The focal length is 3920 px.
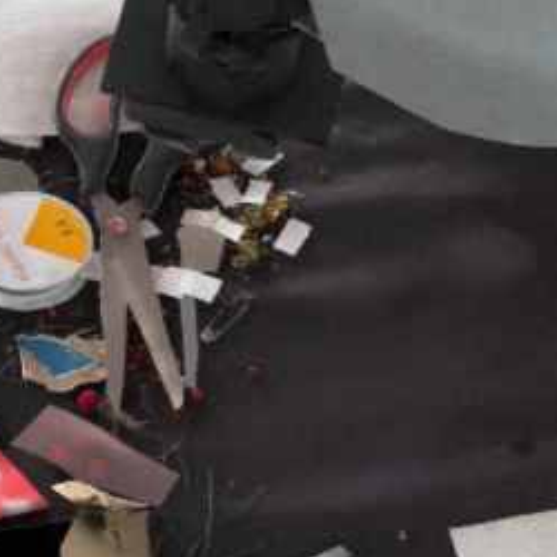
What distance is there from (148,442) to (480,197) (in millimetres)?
226

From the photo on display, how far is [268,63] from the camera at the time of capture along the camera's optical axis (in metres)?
1.67

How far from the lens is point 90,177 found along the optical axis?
1.88 meters

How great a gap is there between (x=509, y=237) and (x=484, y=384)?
0.10 meters

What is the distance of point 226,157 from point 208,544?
0.794 ft

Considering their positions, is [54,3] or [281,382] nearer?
[281,382]

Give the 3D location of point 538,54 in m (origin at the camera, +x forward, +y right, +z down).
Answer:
(1.510, 0.100, -0.086)

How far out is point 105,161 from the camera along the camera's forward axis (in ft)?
6.20

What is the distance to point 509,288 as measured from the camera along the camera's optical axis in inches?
73.52

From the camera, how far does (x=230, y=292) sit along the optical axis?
6.097 feet

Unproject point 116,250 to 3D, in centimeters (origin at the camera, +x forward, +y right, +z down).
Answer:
(185.8, -7.7, -1.3)

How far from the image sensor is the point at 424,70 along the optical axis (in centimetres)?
155.1

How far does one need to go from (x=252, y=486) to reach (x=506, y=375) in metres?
0.14

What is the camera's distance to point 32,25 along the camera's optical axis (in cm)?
196.1

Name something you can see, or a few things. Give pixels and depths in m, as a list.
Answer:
- red packet [1, 491]: 1.761 m
- elastic cord spool [5, 264]: 1.845 m
- black handled scissors [114, 223]: 1.866 m

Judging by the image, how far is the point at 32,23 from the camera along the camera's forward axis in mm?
1962
